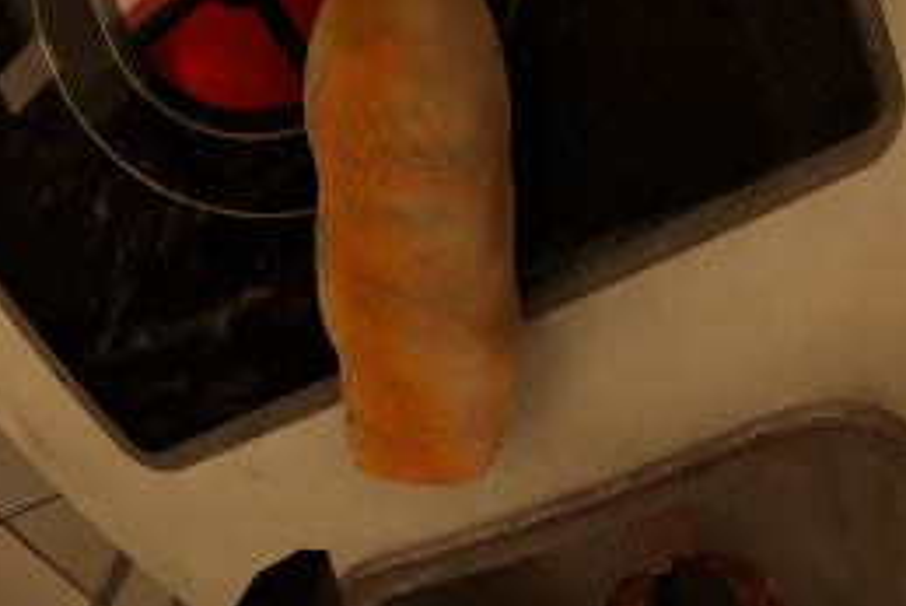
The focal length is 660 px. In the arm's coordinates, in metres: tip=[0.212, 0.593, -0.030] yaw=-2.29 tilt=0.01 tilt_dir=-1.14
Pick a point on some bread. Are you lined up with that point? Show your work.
Bread: pixel (435, 103)
Going straight down, the gripper lands at: (499, 428)
Gap right in the picture ≈ -0.005 m
Gap up in the picture ≈ 0.078 m
Picture right, in the arm's axes = (cos(yaw), sin(yaw)) = (cos(-2.29), sin(-2.29)) = (-0.659, -0.752)
Picture up, in the arm's axes = (-sin(yaw), cos(yaw)) = (0.752, -0.659)
Move = gap right · picture right + gap up · picture up = -0.005 · (-0.659, -0.752) + 0.078 · (0.752, -0.659) = (0.062, -0.048) m
New position = tip + move = (0.212, 0.593) + (0.062, -0.048) = (0.274, 0.545) m
Distance to move = √(0.062² + (-0.048)²) = 0.078 m
Lined up (within 0.02 m)? 0.078 ≥ 0.02, so no
